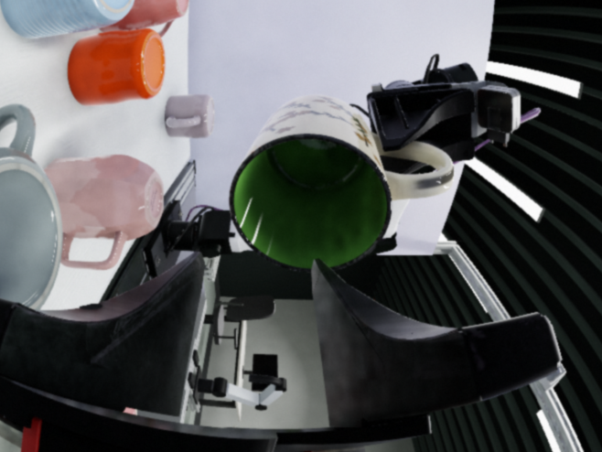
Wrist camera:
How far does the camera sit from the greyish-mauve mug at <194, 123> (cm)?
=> Roughly 52.1 centimeters.
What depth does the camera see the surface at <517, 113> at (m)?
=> Roughly 0.223 meters.
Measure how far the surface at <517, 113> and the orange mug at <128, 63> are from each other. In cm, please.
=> Roughly 37.7 centimeters.
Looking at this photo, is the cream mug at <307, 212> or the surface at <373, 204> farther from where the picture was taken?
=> The cream mug at <307, 212>.
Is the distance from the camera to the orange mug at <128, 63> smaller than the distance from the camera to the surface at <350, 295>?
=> No.
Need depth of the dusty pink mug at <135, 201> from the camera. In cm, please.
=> Roughly 22.2 centimeters.
